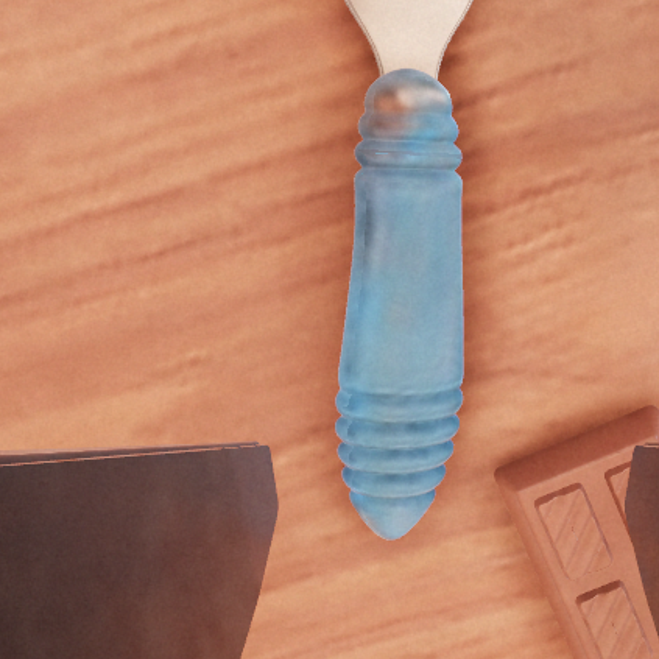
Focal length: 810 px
[request] Left or right: where is point (505, 329) relative to the jaws? Reply in plain English.
[reply] Right, as far as I can tell.
[request] To grab point (555, 421), do I steer left or right? Reply in plain English.
[reply] Going by the photo, right.
[request] Sideways distance, fingertips to the blue handled utensil at (394, 452)? Reply in plain English.
[reply] 1.0 centimeters to the left, more or less.
